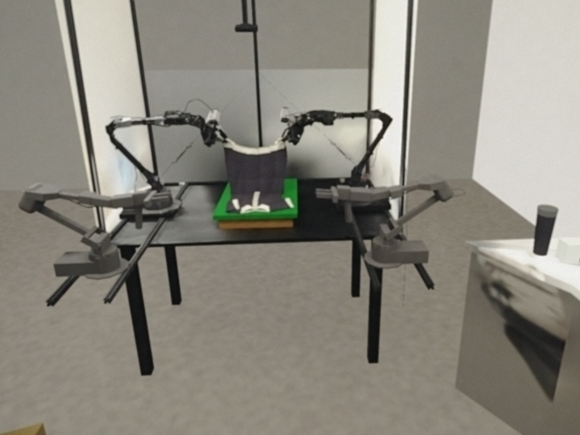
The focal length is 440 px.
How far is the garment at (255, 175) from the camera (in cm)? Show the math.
Real size: about 27.5 cm
Opposite edges: (228, 176), (285, 174)
Size in pixels = sqrt((285 - 228)^2 + (176 - 174)^2) = 57 px
Depth = focal length * real size / size in pixels = 440 * 27.5 / 57 = 212.3 cm
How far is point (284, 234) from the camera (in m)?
1.859
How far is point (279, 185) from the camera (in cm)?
213.1
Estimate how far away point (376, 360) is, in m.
2.166
